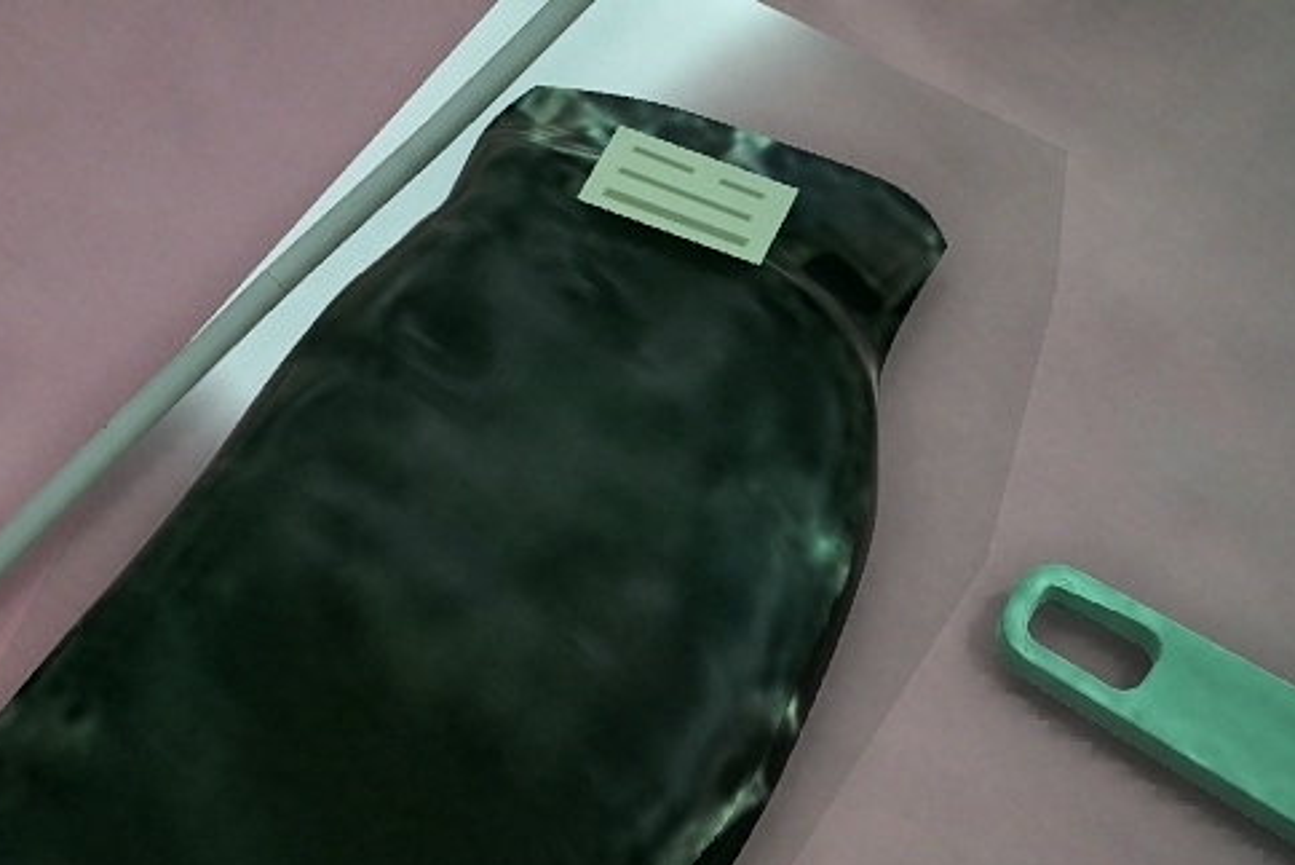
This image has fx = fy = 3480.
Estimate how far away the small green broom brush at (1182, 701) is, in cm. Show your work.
Physical span ≈ 2.3 cm
Endpoints: (1150, 755), (1217, 645)
Apparent span = √((1217 - 1150)² + (755 - 645)²) = 129 px
Distance from the camera = focal length · physical span / apparent span = 3480 · 2.3 / 129 = 62.0 cm
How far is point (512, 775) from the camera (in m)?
0.585
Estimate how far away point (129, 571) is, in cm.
61.1
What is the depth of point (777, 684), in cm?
59.6
